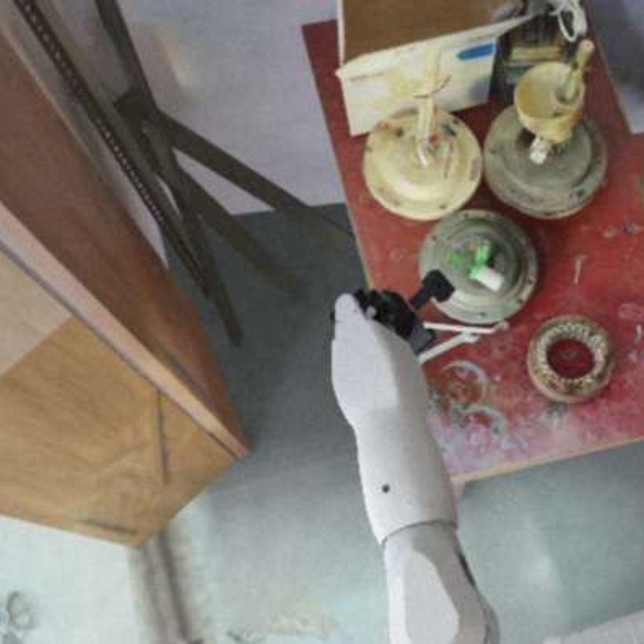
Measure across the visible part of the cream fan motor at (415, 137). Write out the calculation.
Actual size: about 19.2 cm
Edge pixels: (362, 159), (461, 120)
Apparent size = sqrt((461 - 362)^2 + (159 - 120)^2) = 106 px
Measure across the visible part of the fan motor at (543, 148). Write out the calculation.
Actual size: about 25.3 cm
Edge pixels: (532, 66), (553, 217)
Apparent size = sqrt((553 - 532)^2 + (217 - 66)^2) = 152 px
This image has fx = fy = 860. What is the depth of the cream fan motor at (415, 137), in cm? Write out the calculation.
Depth = focal length * actual size / apparent size = 860 * 19.2 / 106 = 155.8 cm
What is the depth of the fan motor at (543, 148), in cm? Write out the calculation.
Depth = focal length * actual size / apparent size = 860 * 25.3 / 152 = 143.1 cm
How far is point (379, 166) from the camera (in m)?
1.494
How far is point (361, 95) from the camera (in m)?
1.470
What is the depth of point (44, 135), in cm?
123.2
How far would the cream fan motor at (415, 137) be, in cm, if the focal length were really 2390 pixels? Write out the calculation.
Depth = focal length * actual size / apparent size = 2390 * 19.2 / 106 = 432.9 cm
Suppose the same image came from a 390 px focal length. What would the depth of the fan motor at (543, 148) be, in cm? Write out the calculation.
Depth = focal length * actual size / apparent size = 390 * 25.3 / 152 = 64.9 cm
